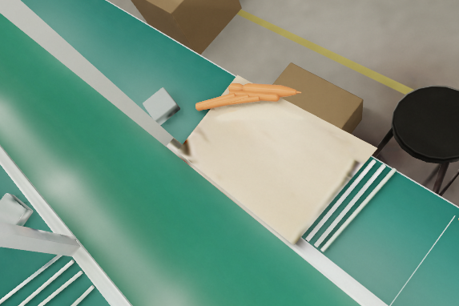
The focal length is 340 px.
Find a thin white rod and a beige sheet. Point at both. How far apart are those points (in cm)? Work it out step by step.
Thin white rod: at (390, 174), depth ≈ 91.6 cm
Beige sheet: at (290, 142), depth ≈ 103.4 cm
Difference in the image plane ≈ 26.7 cm
Depth difference = 103.4 − 91.6 = 11.8 cm
Total distance = √(difference in the image plane² + depth difference²) = √(26.7² + 11.8²) = 29.2 cm
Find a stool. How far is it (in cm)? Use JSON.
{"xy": [446, 116], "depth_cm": 120.2}
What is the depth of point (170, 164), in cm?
111.8
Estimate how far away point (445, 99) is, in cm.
122.7
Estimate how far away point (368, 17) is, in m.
2.078
